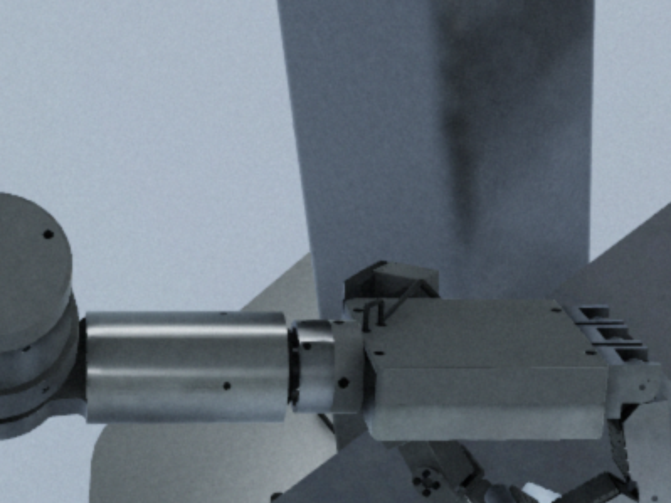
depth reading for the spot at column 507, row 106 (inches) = 43
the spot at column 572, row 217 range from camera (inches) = 48
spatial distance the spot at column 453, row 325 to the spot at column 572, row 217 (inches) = 15
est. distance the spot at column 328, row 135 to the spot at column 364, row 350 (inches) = 13
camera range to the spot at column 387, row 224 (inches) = 46
